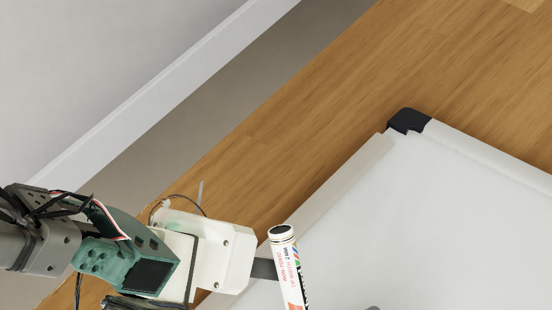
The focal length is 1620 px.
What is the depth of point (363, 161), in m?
1.325
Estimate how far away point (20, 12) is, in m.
2.054
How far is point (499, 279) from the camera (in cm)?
124.4
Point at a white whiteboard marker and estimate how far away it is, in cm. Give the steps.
Location: (285, 247)
Opposite edges: (283, 300), (306, 294)
Apparent size = √((306 − 283)² + (300 − 294)²) = 24 px
Physical size ≈ 1.6 cm
Distance = focal length × physical size ÷ apparent size = 1620 × 1.6 ÷ 24 = 108.0 cm
